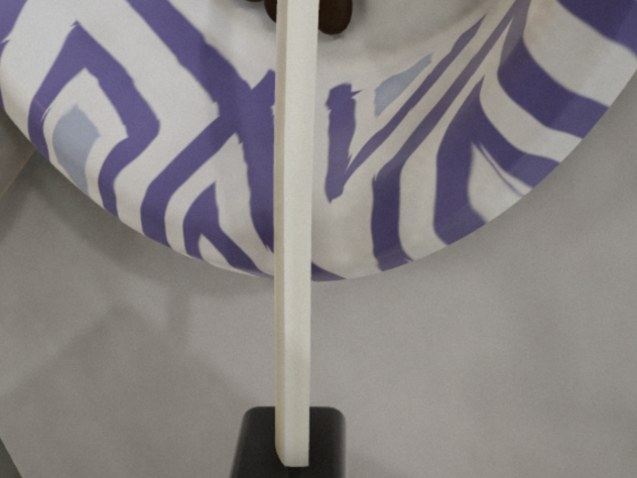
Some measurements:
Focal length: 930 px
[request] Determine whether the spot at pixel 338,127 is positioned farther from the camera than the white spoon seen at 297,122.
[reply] yes
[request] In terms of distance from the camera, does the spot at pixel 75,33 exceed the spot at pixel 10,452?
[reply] no
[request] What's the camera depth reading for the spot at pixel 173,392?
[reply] 23 centimetres.
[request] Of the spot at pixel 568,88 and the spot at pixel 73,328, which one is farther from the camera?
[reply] The spot at pixel 73,328, by depth.
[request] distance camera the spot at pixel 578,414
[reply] I'd estimate 15 centimetres.
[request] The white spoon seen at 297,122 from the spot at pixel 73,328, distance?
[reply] My estimate is 18 centimetres.
